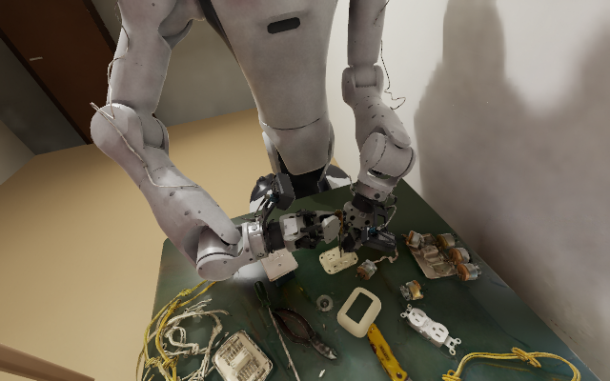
- Estimate depth: the white double outlet located at column 414, row 318. In centimeters, please.
= 48.7
- How far apart are the spot at pixel column 207, row 288 and the white double outlet located at column 414, row 318 in real space, point to point? In centimeters, please.
= 47.7
- Please report the distance between the lens and the spot at pixel column 270, row 369. In centimeters, please.
= 47.1
- Looking at this photo, what's the depth of the spot at pixel column 320, row 120? In centimeters, please.
= 74.7
- Is the spot at pixel column 207, row 288 nearer to the point the photo was taken from than the spot at pixel column 264, row 233? Reply YES or NO.
= NO.
- Which object, the spot at pixel column 418, row 292 or the spot at pixel column 357, row 115, has more distance to the camera?
= spot at pixel column 357, row 115
- i need the depth for the spot at pixel column 223, row 344
In centimeters, please.
= 51.4
